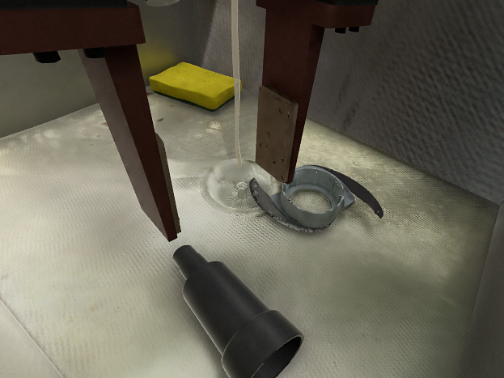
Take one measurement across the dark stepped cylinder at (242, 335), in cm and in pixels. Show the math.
Actual span ≈ 9.3 cm
Edge pixels: (183, 276), (279, 373)
Span in the image = √((279 - 183)² + (373 - 276)²) = 136 px
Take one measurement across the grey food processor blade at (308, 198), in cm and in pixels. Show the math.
Actual span ≈ 10.4 cm
Edge pixels: (262, 209), (363, 187)
Span in the image = √((363 - 262)² + (209 - 187)²) = 103 px
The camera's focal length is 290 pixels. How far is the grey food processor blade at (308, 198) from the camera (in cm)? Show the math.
Distance from the camera = focal length · actual span / span in the image = 290 · 10.4 / 103 = 29.3 cm
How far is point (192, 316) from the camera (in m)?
0.207
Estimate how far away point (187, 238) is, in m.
0.254
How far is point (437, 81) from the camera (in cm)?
30.3
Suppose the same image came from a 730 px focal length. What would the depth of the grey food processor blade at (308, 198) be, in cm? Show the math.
Distance from the camera = focal length · actual span / span in the image = 730 · 10.4 / 103 = 73.7 cm
